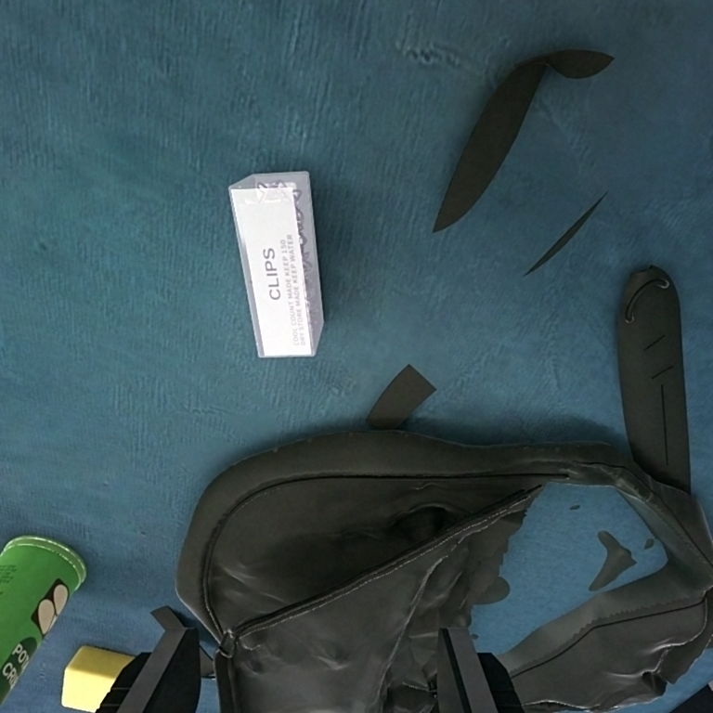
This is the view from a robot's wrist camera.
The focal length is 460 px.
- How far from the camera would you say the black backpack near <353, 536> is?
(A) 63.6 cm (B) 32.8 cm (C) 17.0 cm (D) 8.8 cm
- (B)
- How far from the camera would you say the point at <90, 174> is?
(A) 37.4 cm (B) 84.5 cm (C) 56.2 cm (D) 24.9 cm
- (D)
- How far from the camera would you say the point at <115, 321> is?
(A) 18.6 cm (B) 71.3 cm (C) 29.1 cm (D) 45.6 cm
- (C)
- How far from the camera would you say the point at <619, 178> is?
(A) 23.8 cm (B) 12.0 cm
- (A)
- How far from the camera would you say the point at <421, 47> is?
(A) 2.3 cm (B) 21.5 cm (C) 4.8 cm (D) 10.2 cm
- (B)
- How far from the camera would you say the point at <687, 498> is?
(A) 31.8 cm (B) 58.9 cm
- (A)
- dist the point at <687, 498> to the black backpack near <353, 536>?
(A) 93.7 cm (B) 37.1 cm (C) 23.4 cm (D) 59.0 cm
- (C)
